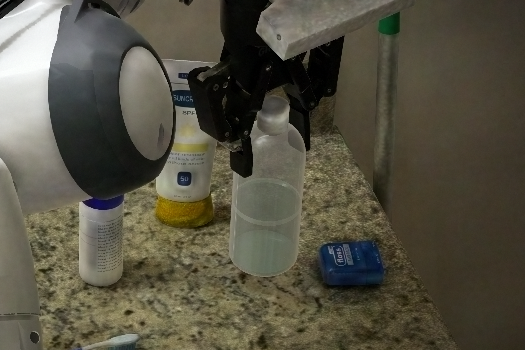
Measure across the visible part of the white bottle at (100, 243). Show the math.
Physical size ≈ 3.6 cm
Opposite edges: (79, 243), (123, 243)
Size in pixels = 123 − 79 = 44 px
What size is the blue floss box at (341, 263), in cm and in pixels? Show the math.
Physical size ≈ 5.3 cm
Opposite edges: (319, 265), (382, 261)
Size in pixels = √((382 − 319)² + (265 − 261)²) = 63 px
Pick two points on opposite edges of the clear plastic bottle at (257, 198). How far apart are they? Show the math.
Physical size ≈ 5.8 cm
Opposite edges: (232, 196), (302, 202)
Size in pixels = √((302 − 232)² + (202 − 196)²) = 70 px
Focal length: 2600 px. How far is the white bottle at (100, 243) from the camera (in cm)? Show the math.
Depth = focal length × physical size ÷ size in pixels = 2600 × 3.6 ÷ 44 = 212.7 cm
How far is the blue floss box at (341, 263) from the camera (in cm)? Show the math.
Depth = focal length × physical size ÷ size in pixels = 2600 × 5.3 ÷ 63 = 218.7 cm
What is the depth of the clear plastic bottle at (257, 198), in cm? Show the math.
Depth = focal length × physical size ÷ size in pixels = 2600 × 5.8 ÷ 70 = 215.4 cm
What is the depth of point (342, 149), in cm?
234.0
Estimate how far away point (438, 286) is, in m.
2.539
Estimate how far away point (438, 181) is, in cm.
245.2
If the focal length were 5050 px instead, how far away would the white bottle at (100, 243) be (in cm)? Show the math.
Depth = focal length × physical size ÷ size in pixels = 5050 × 3.6 ÷ 44 = 413.2 cm
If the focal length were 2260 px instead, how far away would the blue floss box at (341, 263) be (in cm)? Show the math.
Depth = focal length × physical size ÷ size in pixels = 2260 × 5.3 ÷ 63 = 190.1 cm
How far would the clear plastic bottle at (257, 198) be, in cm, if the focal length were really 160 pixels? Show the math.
Depth = focal length × physical size ÷ size in pixels = 160 × 5.8 ÷ 70 = 13.3 cm
